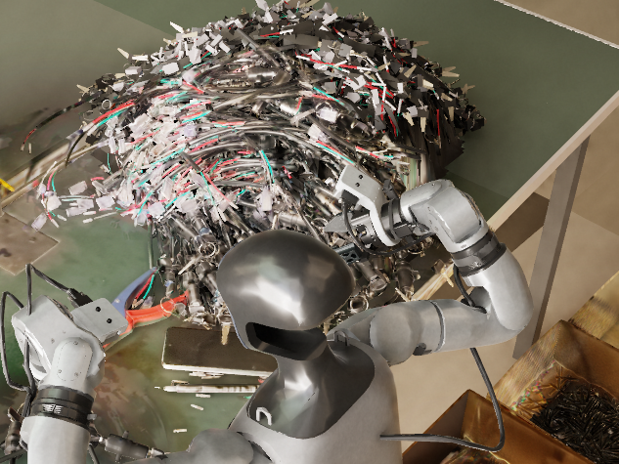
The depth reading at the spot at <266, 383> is 4.8 feet.
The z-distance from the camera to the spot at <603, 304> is 9.9 feet.
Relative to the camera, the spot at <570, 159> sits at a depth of 8.8 feet.
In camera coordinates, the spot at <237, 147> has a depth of 6.4 feet.
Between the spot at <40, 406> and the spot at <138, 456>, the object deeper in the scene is the spot at <138, 456>.
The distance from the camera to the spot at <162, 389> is 5.9 feet.
